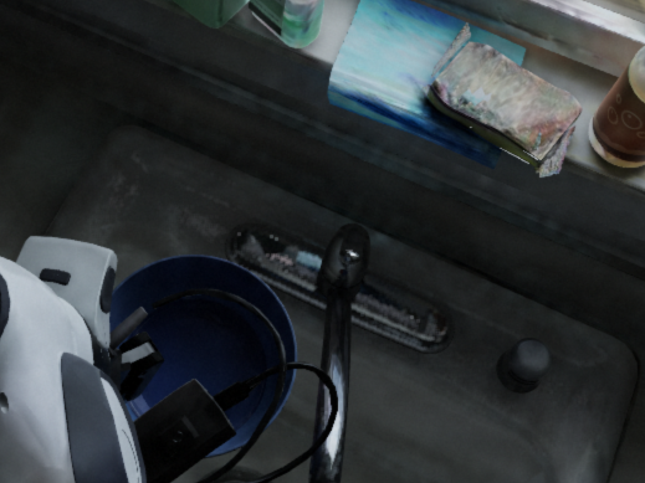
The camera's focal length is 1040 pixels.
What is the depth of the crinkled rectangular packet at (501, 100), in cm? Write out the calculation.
Physical span: about 12.2 cm
Endpoints: (448, 65), (569, 144)
Span in the image = sqrt((569 - 448)^2 + (144 - 65)^2) = 145 px
Distance = focal length * physical span / span in the image = 1040 * 12.2 / 145 = 87.5 cm
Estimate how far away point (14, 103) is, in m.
1.245
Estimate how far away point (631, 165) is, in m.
0.891
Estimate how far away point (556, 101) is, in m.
0.901
